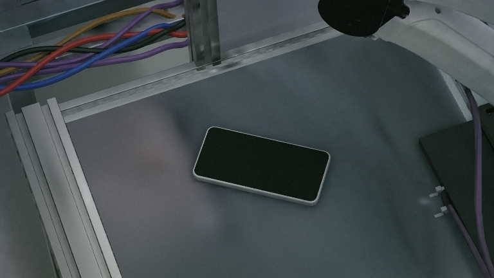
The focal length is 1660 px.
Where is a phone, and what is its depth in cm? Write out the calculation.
Pixel: (217, 154)
Edges: (199, 151), (324, 180)
Size in the image = √((324 − 199)² + (180 − 151)²) = 128 px
Real size ≈ 14.0 cm
Distance from the camera = focal length × real size ÷ size in the image = 1660 × 14.0 ÷ 128 = 181.6 cm
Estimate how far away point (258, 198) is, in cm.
178.4
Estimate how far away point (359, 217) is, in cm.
176.7
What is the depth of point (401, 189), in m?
1.785
